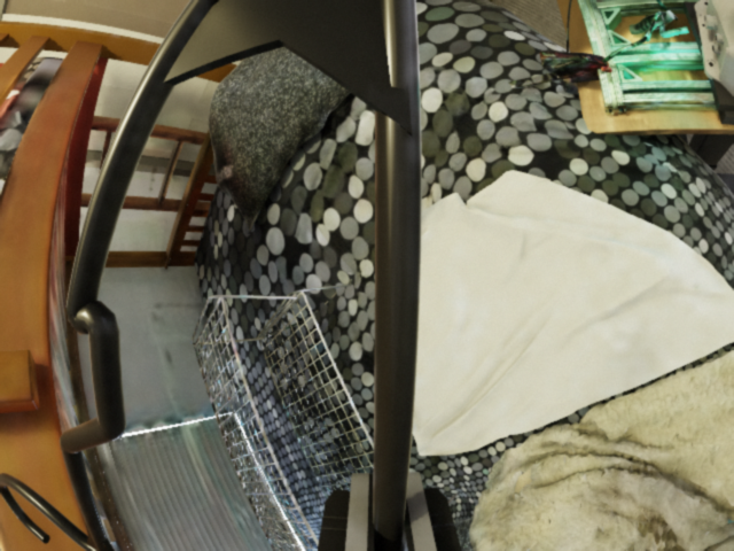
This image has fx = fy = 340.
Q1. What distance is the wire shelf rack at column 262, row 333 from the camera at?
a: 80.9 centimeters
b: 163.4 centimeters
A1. a

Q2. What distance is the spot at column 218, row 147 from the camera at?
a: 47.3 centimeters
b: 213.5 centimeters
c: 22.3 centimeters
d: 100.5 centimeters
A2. d

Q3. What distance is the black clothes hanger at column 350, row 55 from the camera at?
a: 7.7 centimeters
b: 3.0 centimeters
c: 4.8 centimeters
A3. c

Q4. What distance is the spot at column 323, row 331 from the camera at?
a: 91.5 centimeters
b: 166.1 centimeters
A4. a

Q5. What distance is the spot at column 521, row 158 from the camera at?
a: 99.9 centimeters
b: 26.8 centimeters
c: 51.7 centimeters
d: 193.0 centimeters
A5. c

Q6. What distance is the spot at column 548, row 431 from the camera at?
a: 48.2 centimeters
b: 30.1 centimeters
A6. a

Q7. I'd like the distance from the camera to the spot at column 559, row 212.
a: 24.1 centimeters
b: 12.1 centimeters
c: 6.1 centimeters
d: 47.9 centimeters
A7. d

